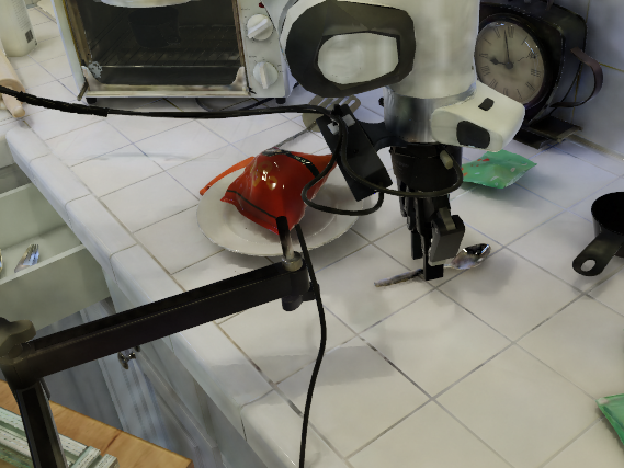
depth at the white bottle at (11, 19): 141.9 centimetres
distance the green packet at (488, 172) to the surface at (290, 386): 40.6 centimetres
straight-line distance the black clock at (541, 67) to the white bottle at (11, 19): 102.7 centimetres
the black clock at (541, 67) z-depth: 94.9 centimetres
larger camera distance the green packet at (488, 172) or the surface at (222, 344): The green packet at (488, 172)
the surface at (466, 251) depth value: 83.4 centimetres
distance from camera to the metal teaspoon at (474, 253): 83.0 centimetres
